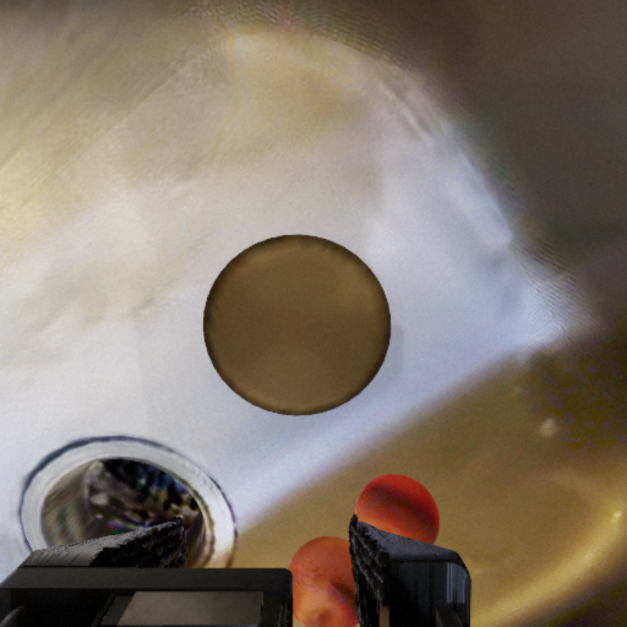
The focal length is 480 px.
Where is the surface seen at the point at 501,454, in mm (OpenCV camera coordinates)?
(93, 70, 239)

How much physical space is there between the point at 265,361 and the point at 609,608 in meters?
0.211

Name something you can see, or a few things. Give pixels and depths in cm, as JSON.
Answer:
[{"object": "brown disc", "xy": [315, 312], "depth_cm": 20.1}]

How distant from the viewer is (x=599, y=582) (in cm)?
24.5

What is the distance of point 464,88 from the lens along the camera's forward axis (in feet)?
0.522

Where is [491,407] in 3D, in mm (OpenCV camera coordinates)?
(85, 45, 230)

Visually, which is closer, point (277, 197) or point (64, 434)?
point (277, 197)

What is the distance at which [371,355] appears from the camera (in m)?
0.208

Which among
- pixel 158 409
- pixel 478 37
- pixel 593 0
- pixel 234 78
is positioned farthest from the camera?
pixel 158 409

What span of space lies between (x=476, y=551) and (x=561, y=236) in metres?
0.177

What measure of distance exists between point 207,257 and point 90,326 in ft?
0.210

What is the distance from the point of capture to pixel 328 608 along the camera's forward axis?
0.225 metres

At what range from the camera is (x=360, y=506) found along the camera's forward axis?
223 mm

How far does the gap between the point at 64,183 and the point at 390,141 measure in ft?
0.425

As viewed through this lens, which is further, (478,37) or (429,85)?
(429,85)

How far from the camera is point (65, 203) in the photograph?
7.70 inches

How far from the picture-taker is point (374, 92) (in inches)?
7.14

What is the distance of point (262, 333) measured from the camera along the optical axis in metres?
0.204
